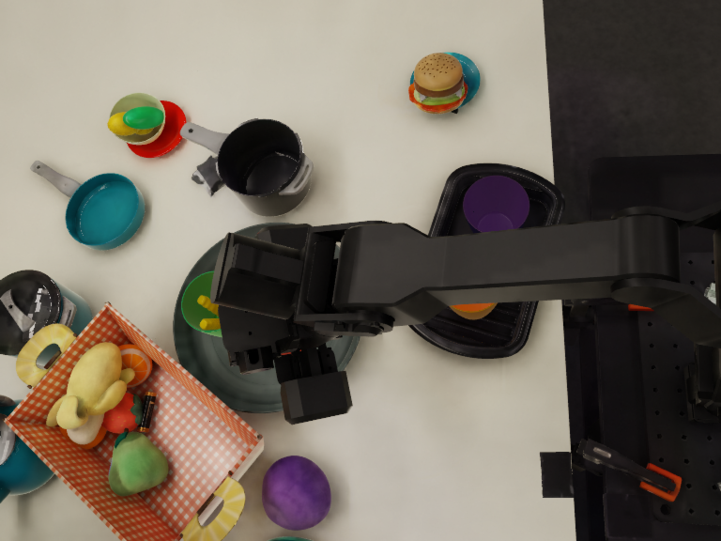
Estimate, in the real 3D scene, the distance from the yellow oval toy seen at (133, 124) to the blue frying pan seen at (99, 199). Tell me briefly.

approx 12.5 centimeters

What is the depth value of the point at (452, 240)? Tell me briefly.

Looks like 45.0 centimeters.

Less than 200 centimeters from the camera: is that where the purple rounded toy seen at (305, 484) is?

Yep

